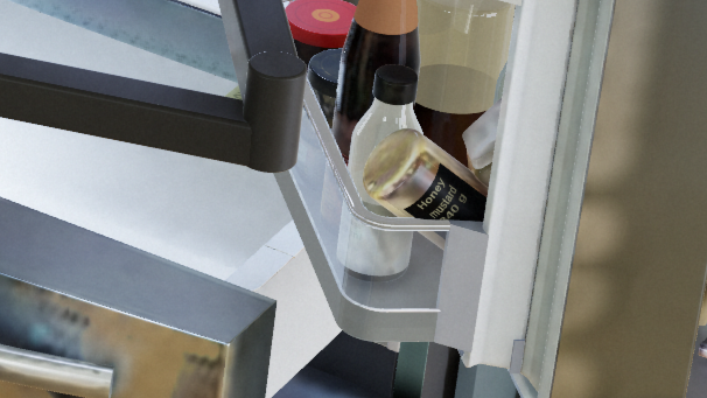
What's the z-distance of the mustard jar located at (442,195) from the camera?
2.90 meters
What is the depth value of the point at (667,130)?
2.84 meters
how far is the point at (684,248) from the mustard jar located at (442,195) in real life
0.17 meters
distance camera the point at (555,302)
2.91 meters
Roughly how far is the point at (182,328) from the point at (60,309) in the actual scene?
0.10 meters
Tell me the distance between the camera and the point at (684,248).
2.90 meters
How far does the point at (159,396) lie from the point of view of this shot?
3.11 meters
